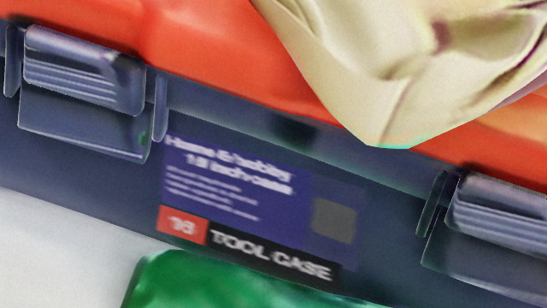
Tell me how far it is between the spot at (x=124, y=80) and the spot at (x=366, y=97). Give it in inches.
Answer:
approx. 5.1 inches
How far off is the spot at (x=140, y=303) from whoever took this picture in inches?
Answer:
approx. 28.0 inches
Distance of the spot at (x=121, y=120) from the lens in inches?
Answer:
approx. 26.6 inches
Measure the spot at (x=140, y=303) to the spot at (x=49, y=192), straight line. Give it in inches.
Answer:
approx. 3.3 inches
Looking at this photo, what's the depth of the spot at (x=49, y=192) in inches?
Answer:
approx. 29.4 inches
